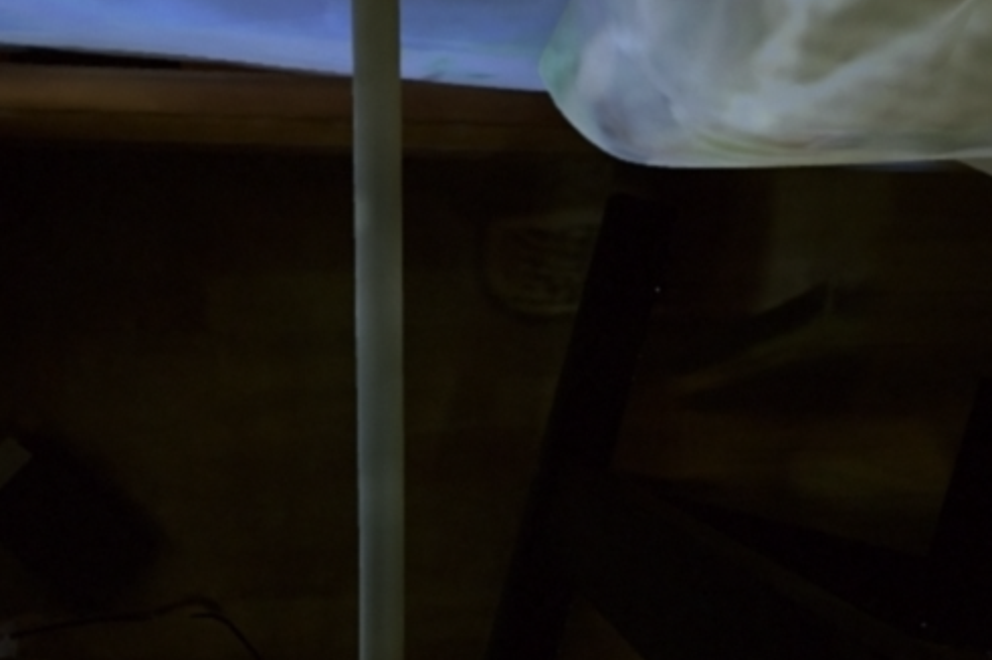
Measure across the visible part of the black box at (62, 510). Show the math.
Actual size ≈ 10.0 cm
Edges: (17, 556), (90, 483)
Size in pixels = √((90 − 17)² + (556 − 483)²) = 103 px
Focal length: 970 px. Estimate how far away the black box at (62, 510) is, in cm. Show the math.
Depth = focal length × actual size ÷ size in pixels = 970 × 10.0 ÷ 103 = 94.2 cm
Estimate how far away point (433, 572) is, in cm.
104.4
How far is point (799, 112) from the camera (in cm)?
25.2
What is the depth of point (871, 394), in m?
1.08
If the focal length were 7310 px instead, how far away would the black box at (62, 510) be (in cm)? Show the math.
Depth = focal length × actual size ÷ size in pixels = 7310 × 10.0 ÷ 103 = 709.7 cm
